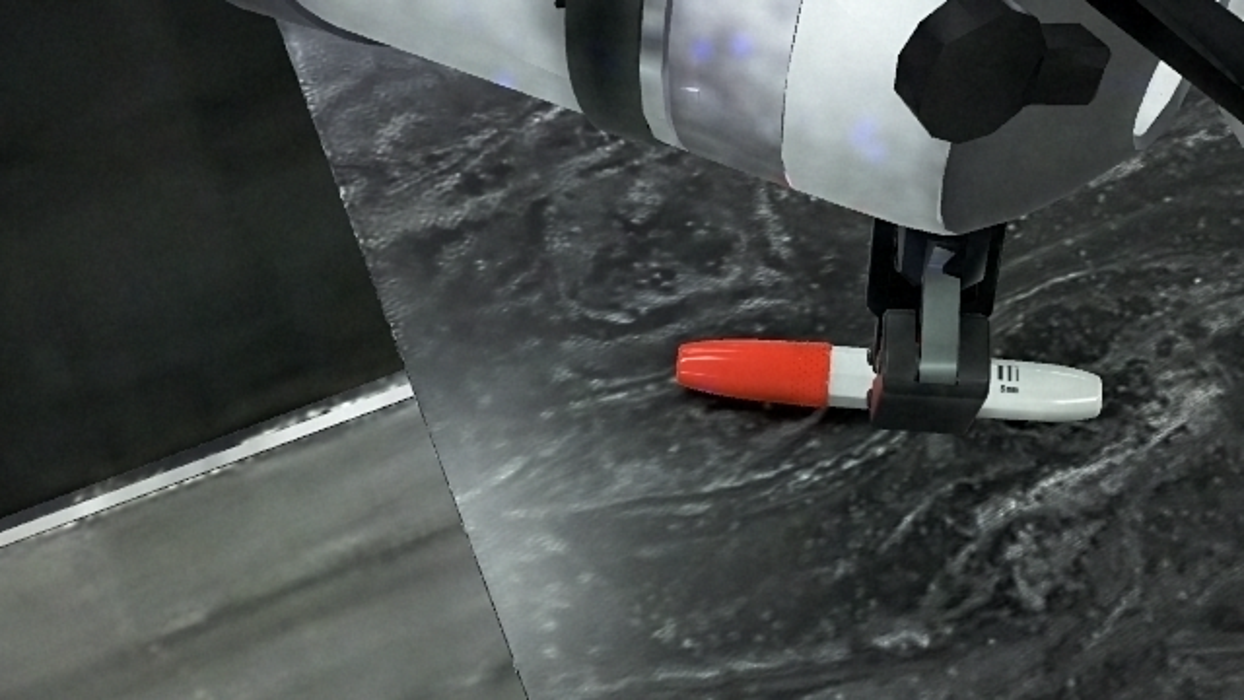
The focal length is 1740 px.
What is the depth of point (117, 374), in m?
1.759
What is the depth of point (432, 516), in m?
1.651
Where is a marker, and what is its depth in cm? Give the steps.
Position in the image: (1011, 397)
Edge pixels: (1038, 419), (1041, 363)
Apparent size = √((1041 - 1038)² + (419 - 363)²) = 56 px
True size ≈ 1.9 cm
Depth = focal length · true size / apparent size = 1740 · 1.9 / 56 = 59.0 cm
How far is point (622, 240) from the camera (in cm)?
62.2
